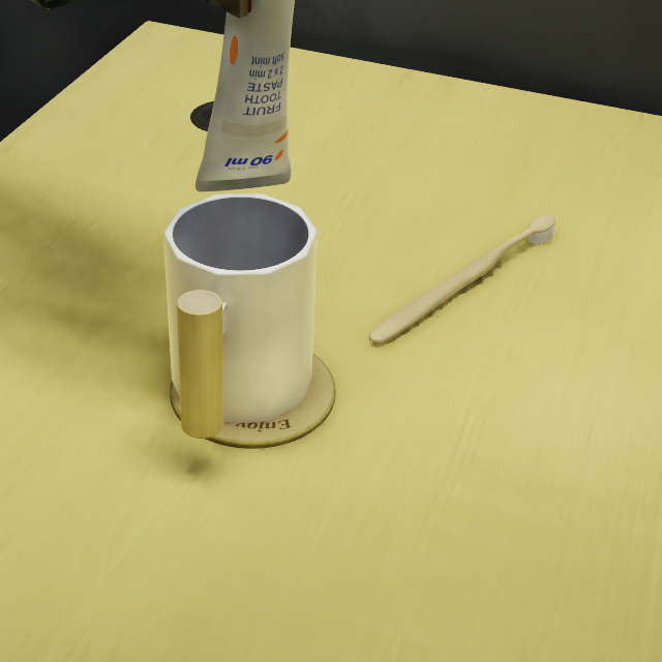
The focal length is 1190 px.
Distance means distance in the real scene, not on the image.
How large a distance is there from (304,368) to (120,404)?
11.2cm

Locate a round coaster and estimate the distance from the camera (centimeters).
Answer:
(240, 434), 67.9 centimeters

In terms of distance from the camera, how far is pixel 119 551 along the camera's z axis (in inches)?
24.14

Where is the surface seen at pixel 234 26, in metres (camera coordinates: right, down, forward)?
(-0.045, -0.143, 0.557)

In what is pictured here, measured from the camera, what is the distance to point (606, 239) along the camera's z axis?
86.5 cm

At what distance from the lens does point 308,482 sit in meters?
0.658

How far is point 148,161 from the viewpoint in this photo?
3.049 ft

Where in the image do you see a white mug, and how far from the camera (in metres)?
(220, 320), 0.600 metres

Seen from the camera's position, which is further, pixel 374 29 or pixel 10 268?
pixel 374 29

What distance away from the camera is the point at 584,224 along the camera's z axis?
87.9 centimetres

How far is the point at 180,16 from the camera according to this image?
116.7 centimetres

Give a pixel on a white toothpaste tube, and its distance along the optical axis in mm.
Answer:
(252,94), 576 mm

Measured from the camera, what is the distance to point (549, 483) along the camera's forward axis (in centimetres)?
66.4

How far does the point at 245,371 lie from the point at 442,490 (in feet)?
0.418

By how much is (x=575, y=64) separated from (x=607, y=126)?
8.8 cm

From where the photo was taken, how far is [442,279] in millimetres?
817

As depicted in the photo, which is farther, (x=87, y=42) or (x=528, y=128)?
(x=87, y=42)

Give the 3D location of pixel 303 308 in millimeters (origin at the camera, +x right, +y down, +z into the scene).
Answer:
(-15, -12, 659)

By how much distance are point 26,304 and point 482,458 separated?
1.035 feet

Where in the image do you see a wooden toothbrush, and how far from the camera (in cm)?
[396, 324], 76.1 cm
